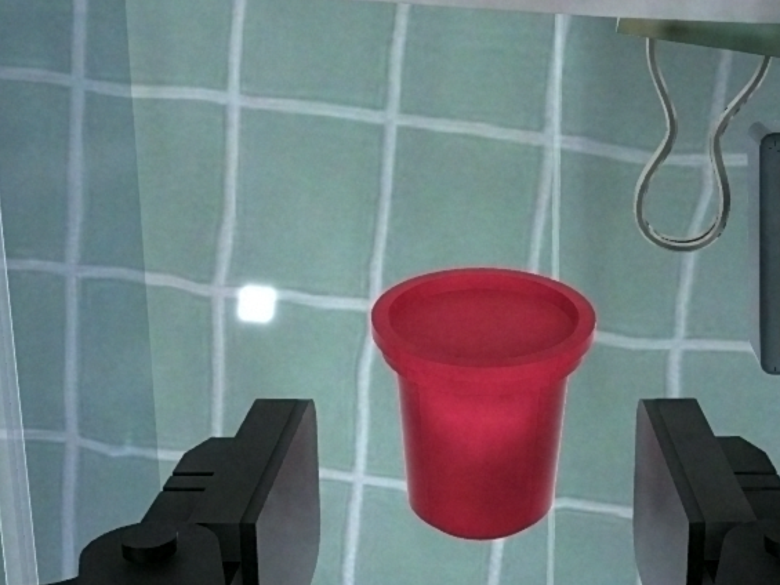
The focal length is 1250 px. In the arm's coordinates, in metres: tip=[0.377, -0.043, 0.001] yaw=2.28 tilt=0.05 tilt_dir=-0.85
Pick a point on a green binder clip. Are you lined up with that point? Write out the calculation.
Green binder clip: at (711, 36)
Going straight down, the gripper lands at: (480, 457)
Offset right in the image ≈ 0.030 m
Offset up in the image ≈ 0.052 m
Image right, in the arm's axes = (cos(yaw), sin(yaw)) = (cos(2.28), sin(2.28)) = (-0.651, 0.759)
Image up, in the arm's axes = (-sin(yaw), cos(yaw)) = (-0.759, -0.651)
Move = offset right · image right + offset up · image up = 0.030 · (-0.651, 0.759) + 0.052 · (-0.759, -0.651) = (-0.059, -0.011) m
New position = tip + move = (0.377, -0.043) + (-0.059, -0.011) = (0.318, -0.054) m
Length of the move = √((-0.059)² + (-0.011)²) = 0.060 m
Lined up (within 0.02 m)? 0.060 ≥ 0.02, so no
